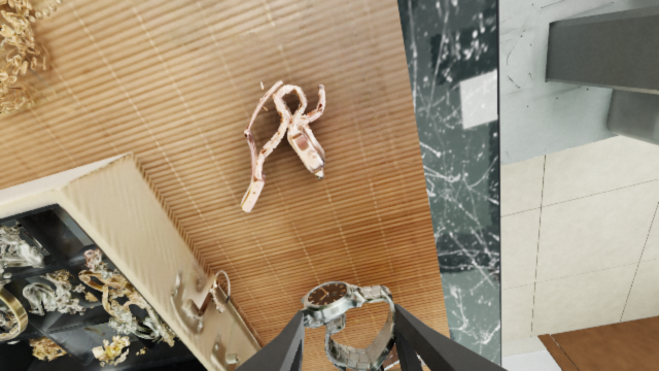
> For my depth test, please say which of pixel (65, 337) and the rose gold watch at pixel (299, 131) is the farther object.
pixel (65, 337)
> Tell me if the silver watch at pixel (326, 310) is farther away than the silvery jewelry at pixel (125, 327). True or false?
false
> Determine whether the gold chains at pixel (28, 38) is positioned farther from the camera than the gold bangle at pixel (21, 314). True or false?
false
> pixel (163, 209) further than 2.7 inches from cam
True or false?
true
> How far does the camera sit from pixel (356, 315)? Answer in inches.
7.5
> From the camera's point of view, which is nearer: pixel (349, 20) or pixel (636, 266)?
pixel (349, 20)
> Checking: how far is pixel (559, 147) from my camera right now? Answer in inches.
25.8
